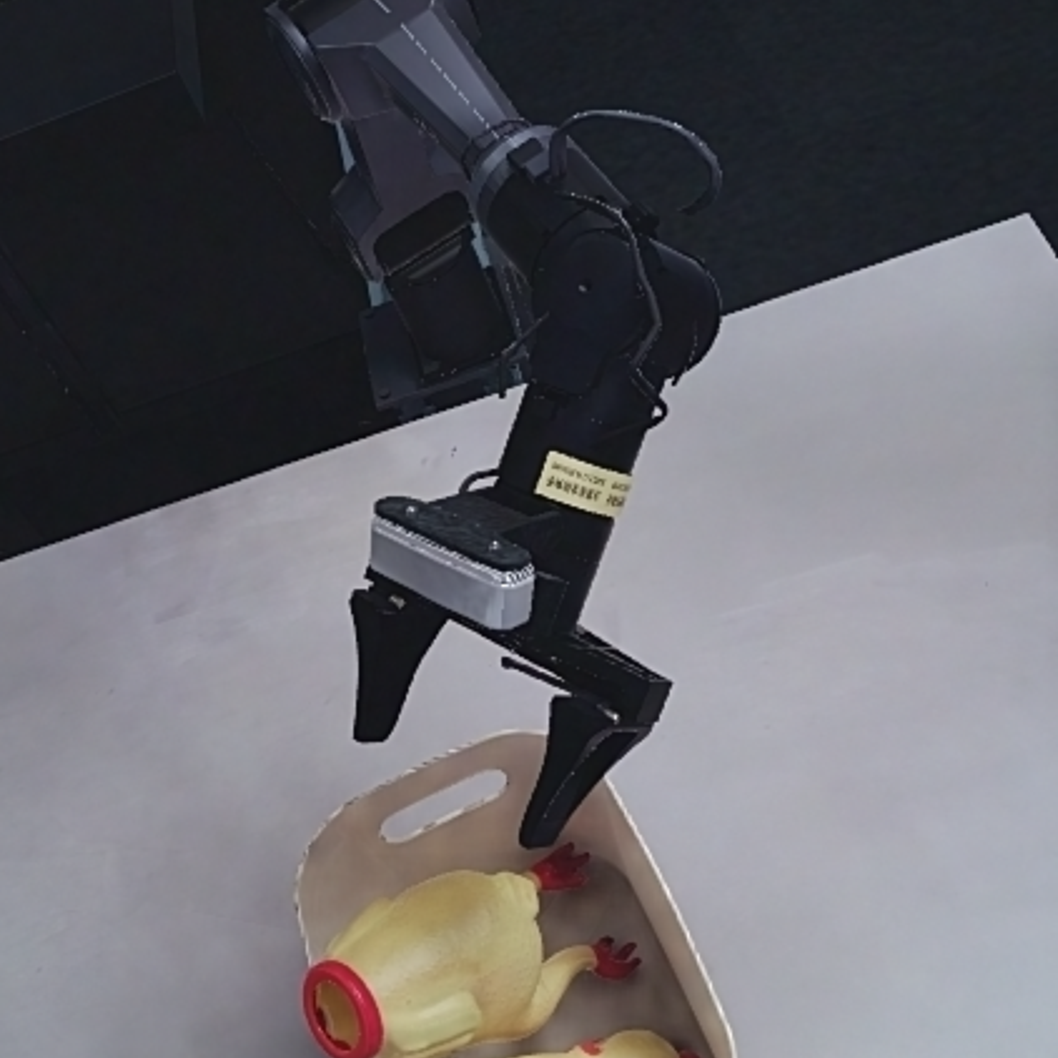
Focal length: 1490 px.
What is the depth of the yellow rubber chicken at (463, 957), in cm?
72.8
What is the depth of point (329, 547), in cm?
111.6
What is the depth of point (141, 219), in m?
1.451
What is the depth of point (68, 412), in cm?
126.0
